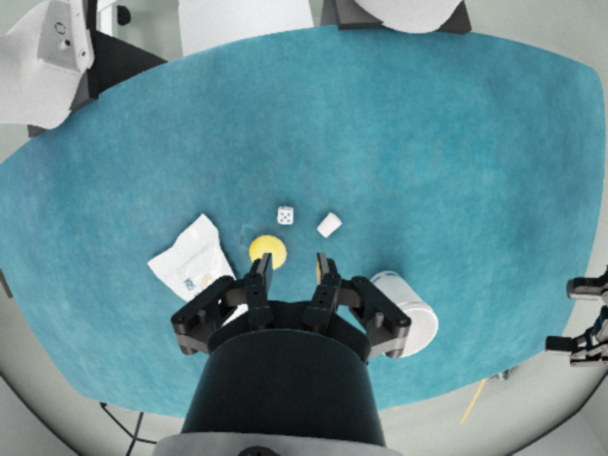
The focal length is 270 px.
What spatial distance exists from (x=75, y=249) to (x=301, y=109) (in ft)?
1.417

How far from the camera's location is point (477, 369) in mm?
439

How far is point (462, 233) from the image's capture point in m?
0.330

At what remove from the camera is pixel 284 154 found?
0.297 metres

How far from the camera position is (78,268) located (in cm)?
35.3

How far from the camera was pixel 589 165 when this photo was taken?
28.5 cm

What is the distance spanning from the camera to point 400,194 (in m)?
0.312

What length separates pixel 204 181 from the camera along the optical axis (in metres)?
0.306

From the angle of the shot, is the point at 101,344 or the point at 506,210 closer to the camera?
the point at 506,210

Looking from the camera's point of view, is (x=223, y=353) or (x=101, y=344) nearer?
(x=223, y=353)

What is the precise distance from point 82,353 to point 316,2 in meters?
1.362

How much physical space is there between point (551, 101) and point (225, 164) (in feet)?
1.653

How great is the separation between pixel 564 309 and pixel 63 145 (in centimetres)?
105.9

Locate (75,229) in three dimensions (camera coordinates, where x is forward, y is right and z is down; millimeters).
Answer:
(328, -380, 3)

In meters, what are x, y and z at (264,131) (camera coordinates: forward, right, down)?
(0.288, -0.045, -0.110)

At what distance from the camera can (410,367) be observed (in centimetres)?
42.0

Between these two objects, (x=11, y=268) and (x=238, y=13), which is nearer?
(x=11, y=268)

